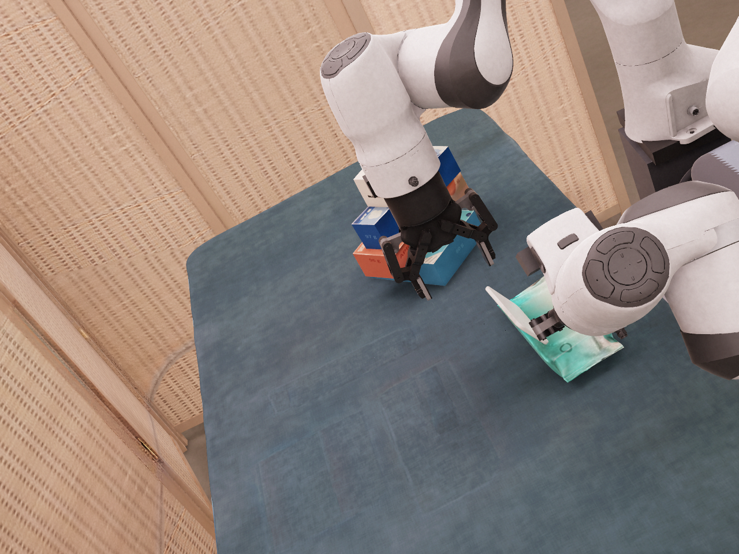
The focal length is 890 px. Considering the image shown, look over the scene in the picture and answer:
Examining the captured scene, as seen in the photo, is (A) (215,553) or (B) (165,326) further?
(B) (165,326)

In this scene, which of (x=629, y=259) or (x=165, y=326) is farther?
(x=165, y=326)

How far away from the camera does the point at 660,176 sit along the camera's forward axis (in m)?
1.49

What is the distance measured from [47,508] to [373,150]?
1086 millimetres

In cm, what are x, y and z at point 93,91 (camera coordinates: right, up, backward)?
(-63.9, 43.0, -206.0)

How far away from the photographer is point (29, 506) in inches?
65.23

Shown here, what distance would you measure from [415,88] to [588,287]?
1.225 ft

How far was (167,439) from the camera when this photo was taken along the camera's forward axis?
8.230 ft

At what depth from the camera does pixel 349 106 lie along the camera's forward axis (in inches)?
39.22

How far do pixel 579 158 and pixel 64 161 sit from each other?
1.34 meters

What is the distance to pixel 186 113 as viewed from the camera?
2.13 metres

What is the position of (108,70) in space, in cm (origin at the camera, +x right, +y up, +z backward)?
(-59.5, 47.2, -202.8)

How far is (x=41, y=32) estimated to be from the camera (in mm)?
1969

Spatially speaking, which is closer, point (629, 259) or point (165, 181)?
point (629, 259)

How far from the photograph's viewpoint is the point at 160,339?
97.05 inches

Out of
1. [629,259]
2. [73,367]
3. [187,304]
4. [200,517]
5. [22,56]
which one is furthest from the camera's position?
[187,304]

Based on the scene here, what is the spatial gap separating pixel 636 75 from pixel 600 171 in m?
1.08

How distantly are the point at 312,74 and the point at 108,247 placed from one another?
2.251ft

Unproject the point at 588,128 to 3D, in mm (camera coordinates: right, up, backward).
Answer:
(591, 400, -2398)

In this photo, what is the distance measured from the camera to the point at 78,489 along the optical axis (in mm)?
1788

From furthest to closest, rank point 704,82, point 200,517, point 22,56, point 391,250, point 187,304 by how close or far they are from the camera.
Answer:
point 187,304 > point 200,517 > point 22,56 > point 704,82 > point 391,250

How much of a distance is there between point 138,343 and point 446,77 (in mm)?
1696

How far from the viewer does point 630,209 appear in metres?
0.81
